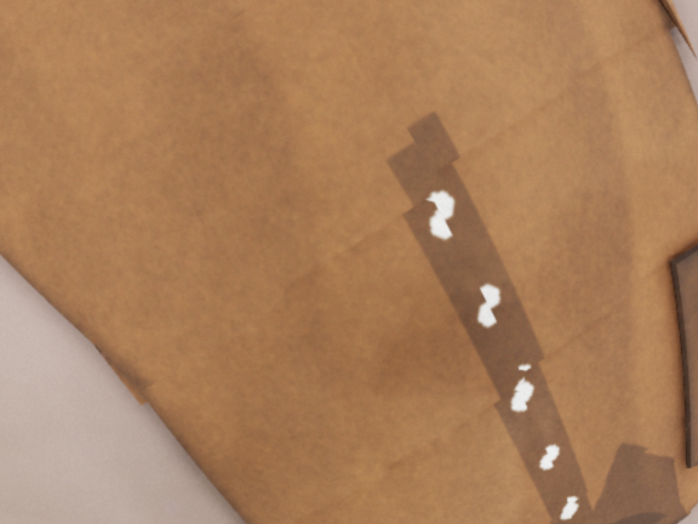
camera-to-spot at pixel x=35, y=307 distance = 15.6 centimetres
sensor-to-spot at pixel x=379, y=376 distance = 17.1 centimetres
point-to-point distance the spot at pixel x=249, y=351–the spot at pixel x=694, y=465 = 22.3 centimetres
the spot at pixel x=6, y=243 or the spot at pixel x=493, y=391 in front = the spot at pixel x=6, y=243
range offset the spot at pixel x=694, y=465 behind the spot at pixel x=249, y=351 = 3.8 centimetres
